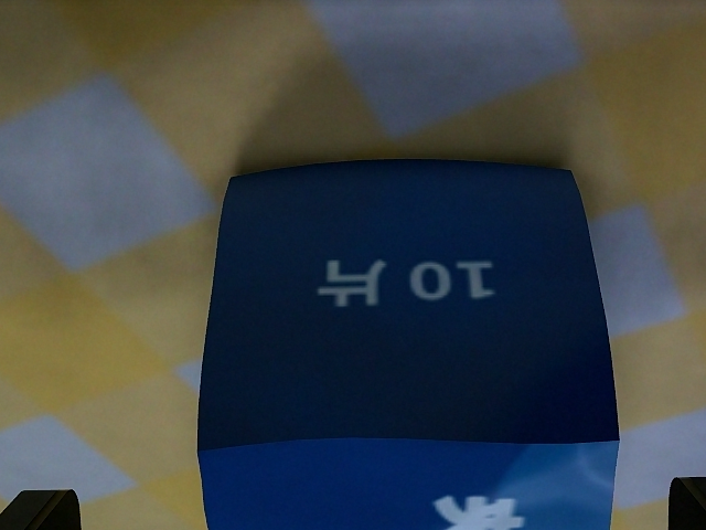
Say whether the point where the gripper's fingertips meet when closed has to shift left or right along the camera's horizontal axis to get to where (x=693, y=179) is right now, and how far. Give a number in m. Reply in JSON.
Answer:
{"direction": "right", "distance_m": 0.046}

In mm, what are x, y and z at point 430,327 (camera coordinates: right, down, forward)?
(9, 7, 116)

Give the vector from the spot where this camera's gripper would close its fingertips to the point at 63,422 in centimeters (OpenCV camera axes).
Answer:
(-5.8, -1.0, 3.8)

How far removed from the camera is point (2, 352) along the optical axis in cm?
17.0

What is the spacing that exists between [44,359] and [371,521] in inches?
3.14

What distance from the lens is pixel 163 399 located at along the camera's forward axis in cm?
18.0

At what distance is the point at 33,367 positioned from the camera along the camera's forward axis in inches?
6.82

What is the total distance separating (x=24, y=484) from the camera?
0.657 ft

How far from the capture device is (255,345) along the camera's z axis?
0.116m

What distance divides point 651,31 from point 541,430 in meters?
0.054

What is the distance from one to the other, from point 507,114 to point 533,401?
1.72 inches

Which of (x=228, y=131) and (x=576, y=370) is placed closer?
(x=576, y=370)

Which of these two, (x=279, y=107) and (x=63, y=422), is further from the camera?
(x=63, y=422)

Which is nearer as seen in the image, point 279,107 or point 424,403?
point 424,403

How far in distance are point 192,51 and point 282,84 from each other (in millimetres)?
13

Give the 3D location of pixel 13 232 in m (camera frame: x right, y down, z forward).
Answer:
(-0.052, -0.005, 0.150)

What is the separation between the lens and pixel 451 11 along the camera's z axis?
0.401 ft

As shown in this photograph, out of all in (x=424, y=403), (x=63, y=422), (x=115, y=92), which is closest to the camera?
(x=424, y=403)

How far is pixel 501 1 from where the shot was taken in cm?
12.1

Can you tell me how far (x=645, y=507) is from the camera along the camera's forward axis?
206mm

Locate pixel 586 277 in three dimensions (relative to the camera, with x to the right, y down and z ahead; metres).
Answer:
(0.029, 0.002, 0.121)

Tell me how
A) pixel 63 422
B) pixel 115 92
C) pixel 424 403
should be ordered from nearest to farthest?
pixel 424 403 → pixel 115 92 → pixel 63 422

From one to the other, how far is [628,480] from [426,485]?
0.102 meters

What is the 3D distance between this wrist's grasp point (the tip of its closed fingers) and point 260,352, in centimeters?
4.6

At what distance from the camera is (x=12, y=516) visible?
5.07 inches

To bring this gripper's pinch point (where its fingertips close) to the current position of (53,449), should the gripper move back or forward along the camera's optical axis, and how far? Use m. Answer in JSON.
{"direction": "forward", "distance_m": 0.044}

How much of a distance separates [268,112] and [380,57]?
1.7cm
